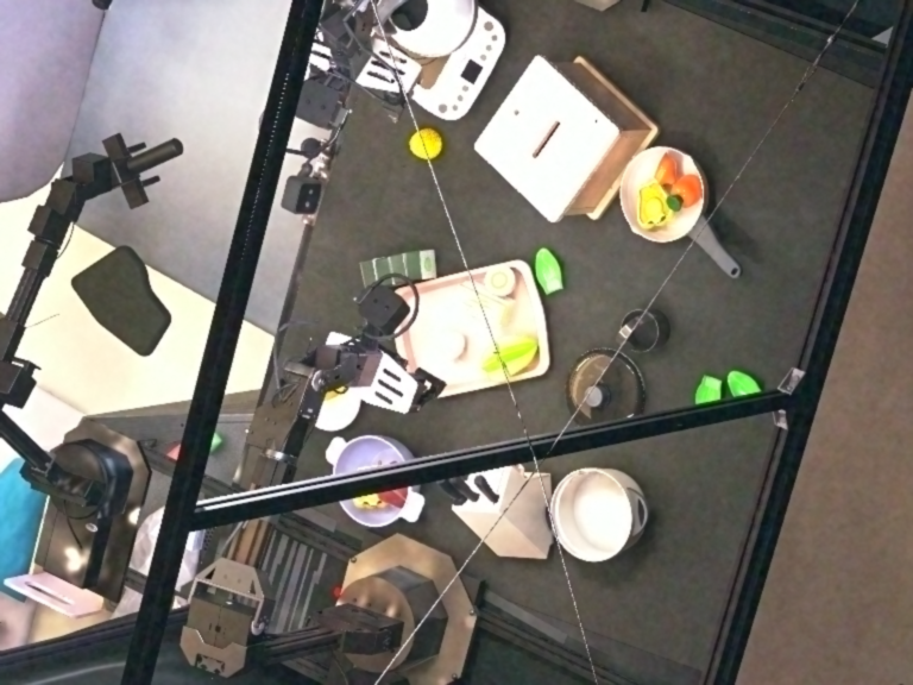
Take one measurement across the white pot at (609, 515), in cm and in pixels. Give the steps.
Real span: about 11.8 cm
Edge pixels: (577, 469), (619, 553)
Span in pixels = sqrt((619 - 577)^2 + (553 - 469)^2) = 94 px
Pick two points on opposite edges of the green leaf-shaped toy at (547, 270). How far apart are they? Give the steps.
Real span: about 5.5 cm
Edge pixels: (540, 250), (554, 291)
Span in pixels = sqrt((554 - 540)^2 + (291 - 250)^2) = 43 px
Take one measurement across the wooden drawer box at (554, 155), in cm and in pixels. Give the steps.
Real span: about 18.8 cm
Edge pixels: (525, 198), (608, 79)
Span in pixels = sqrt((608 - 525)^2 + (198 - 79)^2) = 145 px
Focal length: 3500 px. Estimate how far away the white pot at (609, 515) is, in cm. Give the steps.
Distance = focal length * real span / span in pixels = 3500 * 11.8 / 94 = 439.4 cm
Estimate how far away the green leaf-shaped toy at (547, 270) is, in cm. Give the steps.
Distance = focal length * real span / span in pixels = 3500 * 5.5 / 43 = 447.7 cm
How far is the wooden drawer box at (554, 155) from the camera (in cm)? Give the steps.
Distance = focal length * real span / span in pixels = 3500 * 18.8 / 145 = 453.8 cm
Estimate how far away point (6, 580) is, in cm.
574.3
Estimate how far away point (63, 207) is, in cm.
454.2
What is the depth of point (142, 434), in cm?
502.2
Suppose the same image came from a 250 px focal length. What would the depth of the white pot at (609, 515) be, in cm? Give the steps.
Distance = focal length * real span / span in pixels = 250 * 11.8 / 94 = 31.4 cm
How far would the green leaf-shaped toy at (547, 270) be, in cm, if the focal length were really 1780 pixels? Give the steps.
Distance = focal length * real span / span in pixels = 1780 * 5.5 / 43 = 227.7 cm
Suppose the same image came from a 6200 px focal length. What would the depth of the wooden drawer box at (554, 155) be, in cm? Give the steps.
Distance = focal length * real span / span in pixels = 6200 * 18.8 / 145 = 803.9 cm
